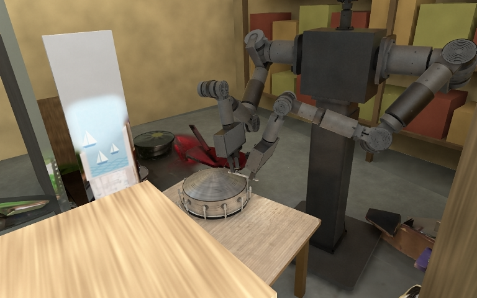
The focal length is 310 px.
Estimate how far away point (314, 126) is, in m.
1.351
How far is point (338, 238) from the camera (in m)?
1.589
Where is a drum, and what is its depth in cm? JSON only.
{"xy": [223, 192], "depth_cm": 122.9}
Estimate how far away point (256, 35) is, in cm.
139.7
